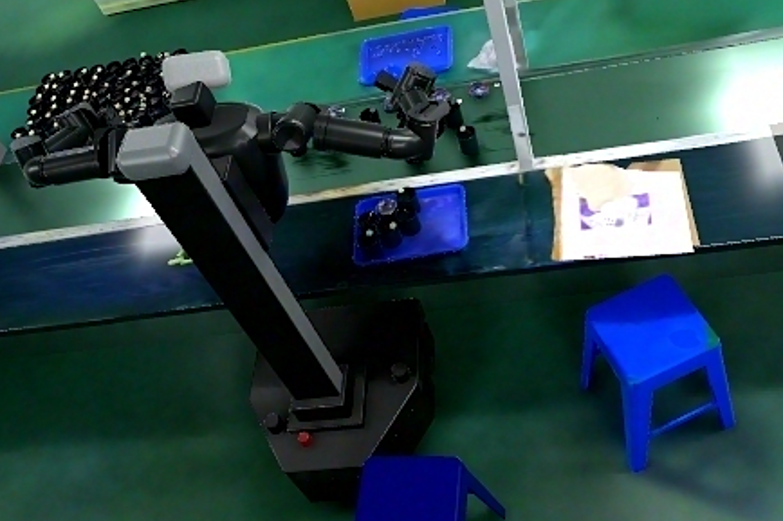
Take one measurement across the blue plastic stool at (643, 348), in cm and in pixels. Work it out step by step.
Real span ≈ 42.9 cm
Edges: (617, 295), (680, 423)
Span in the image = sqrt((680 - 617)^2 + (423 - 295)^2) = 143 px
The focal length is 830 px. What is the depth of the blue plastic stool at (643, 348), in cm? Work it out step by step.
Depth = focal length * real span / span in the image = 830 * 42.9 / 143 = 249.0 cm
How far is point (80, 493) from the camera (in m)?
3.016
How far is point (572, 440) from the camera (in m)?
2.700
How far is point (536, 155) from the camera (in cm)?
249.7
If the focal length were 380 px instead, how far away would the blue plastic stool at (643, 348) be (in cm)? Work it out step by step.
Depth = focal length * real span / span in the image = 380 * 42.9 / 143 = 114.0 cm
